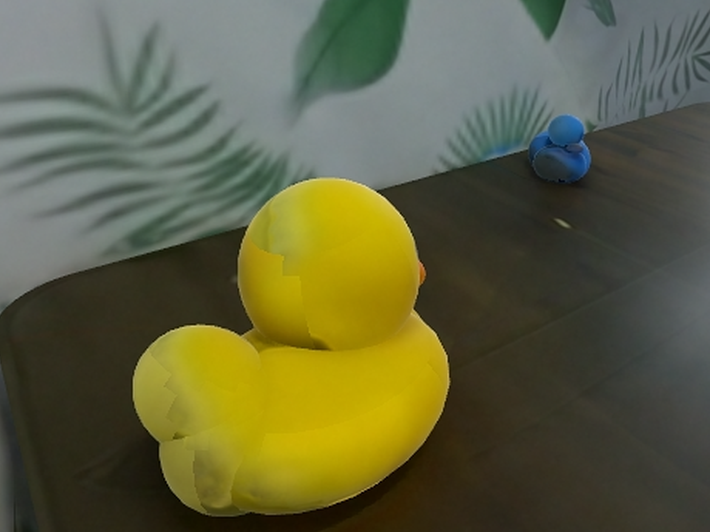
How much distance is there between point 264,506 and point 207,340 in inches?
1.79

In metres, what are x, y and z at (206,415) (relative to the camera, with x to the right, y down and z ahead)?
(-0.037, 0.037, 0.178)

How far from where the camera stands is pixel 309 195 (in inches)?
7.51

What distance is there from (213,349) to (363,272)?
0.145 ft

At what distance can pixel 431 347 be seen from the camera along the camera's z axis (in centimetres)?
20.9

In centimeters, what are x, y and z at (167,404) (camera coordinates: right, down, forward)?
(-4.6, 3.4, 18.0)

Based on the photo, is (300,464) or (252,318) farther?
(252,318)

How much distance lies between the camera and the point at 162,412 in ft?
0.592

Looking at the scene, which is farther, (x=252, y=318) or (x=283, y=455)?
(x=252, y=318)

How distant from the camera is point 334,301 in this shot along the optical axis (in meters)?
0.183

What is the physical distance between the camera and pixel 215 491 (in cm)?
18.2

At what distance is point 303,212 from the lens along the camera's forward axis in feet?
0.612

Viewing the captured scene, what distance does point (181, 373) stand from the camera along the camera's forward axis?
0.593ft

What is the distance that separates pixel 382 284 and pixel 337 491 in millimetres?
55

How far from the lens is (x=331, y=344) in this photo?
19.0cm

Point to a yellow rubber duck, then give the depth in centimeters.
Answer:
[326, 259], 18.1 centimeters

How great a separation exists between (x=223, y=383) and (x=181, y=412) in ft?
0.038
